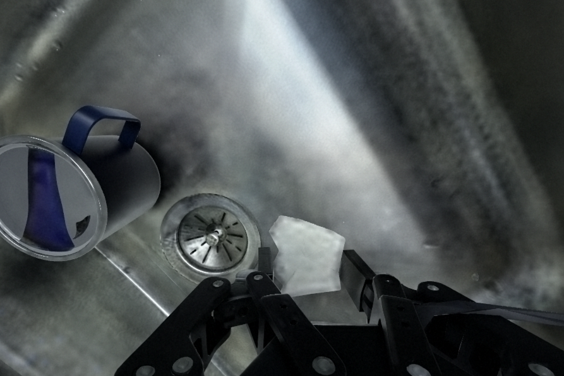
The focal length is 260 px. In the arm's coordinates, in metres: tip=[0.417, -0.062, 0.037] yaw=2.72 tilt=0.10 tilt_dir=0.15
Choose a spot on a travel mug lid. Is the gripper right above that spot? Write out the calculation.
Travel mug lid: pixel (19, 176)
Spot straight below the gripper: (295, 208)
Error right in the picture ≈ -0.199 m
Error up in the picture ≈ 0.046 m
Picture right, in the arm's axes = (cos(yaw), sin(yaw)) = (cos(2.72), sin(2.72)) = (-0.912, 0.409)
Picture up, in the arm's axes = (-sin(yaw), cos(yaw)) = (-0.409, -0.912)
Move = error right · picture right + error up · picture up = -0.199 · (-0.912, 0.409) + 0.046 · (-0.409, -0.912) = (0.163, -0.123) m
New position = tip + move = (0.417, -0.062) + (0.163, -0.123) = (0.580, -0.185) m
Distance to move = √(0.163² + (-0.123)²) = 0.204 m
Lined up (within 0.02 m)? 0.204 ≥ 0.02, so no
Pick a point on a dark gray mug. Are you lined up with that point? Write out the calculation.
Dark gray mug: pixel (126, 165)
Spot straight below the gripper: (295, 208)
Error right in the picture ≈ -0.150 m
Error up in the picture ≈ 0.049 m
Picture right, in the arm's axes = (cos(yaw), sin(yaw)) = (cos(2.72), sin(2.72)) = (-0.912, 0.409)
Picture up, in the arm's axes = (-sin(yaw), cos(yaw)) = (-0.409, -0.912)
Move = error right · picture right + error up · picture up = -0.150 · (-0.912, 0.409) + 0.049 · (-0.409, -0.912) = (0.117, -0.106) m
New position = tip + move = (0.417, -0.062) + (0.117, -0.106) = (0.534, -0.168) m
Distance to move = √(0.117² + (-0.106)²) = 0.158 m
Lined up (within 0.02 m)? 0.158 ≥ 0.02, so no
